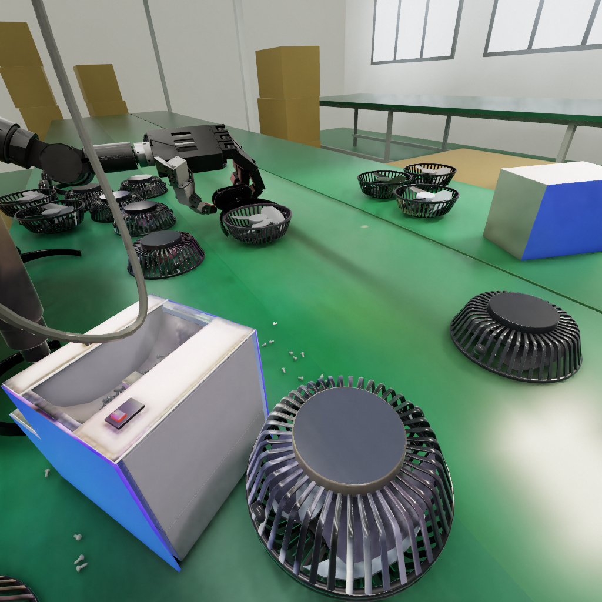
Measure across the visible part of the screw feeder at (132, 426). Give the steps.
Real size ≈ 17.4 cm
Edges: (80, 490), (221, 318)
Size in the image = √((221 − 80)² + (490 − 318)²) = 222 px
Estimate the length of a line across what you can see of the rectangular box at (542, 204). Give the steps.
Real size ≈ 16.9 cm
Edges: (539, 165), (547, 257)
Size in the image = √((547 − 539)² + (257 − 165)²) = 92 px
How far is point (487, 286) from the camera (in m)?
0.544
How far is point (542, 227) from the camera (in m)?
0.575
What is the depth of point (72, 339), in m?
0.158
